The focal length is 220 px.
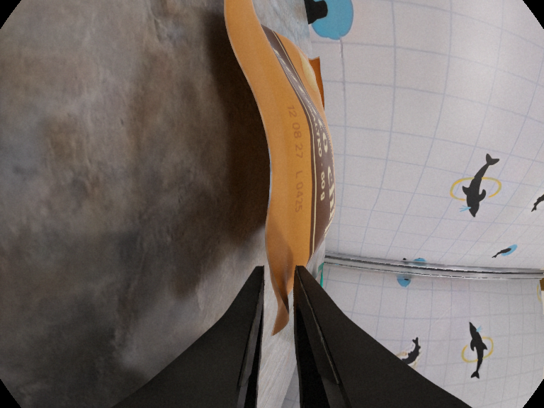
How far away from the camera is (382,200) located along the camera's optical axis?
0.435m

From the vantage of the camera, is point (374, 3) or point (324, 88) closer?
point (374, 3)

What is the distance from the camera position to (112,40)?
0.035 m

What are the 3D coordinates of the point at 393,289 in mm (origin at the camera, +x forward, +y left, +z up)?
(570, -367, -258)

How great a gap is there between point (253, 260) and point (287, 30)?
181 millimetres

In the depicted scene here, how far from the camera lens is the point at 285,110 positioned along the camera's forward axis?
0.067 metres

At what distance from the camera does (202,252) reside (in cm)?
8.6

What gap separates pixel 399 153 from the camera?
0.337m

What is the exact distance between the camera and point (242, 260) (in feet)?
0.401

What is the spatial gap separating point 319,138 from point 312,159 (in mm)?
14

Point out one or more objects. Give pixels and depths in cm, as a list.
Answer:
- orange snack bag [295, 191]: 7.6 cm

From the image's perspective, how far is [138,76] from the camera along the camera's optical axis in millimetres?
46

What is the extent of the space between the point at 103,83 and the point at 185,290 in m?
0.074

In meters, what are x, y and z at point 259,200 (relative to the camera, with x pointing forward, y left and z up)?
(0.136, 0.008, 0.002)

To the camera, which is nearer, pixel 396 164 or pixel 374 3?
pixel 374 3

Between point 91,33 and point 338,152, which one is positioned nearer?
point 91,33

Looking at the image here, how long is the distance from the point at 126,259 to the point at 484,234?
2.242 feet

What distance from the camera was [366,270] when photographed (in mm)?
625
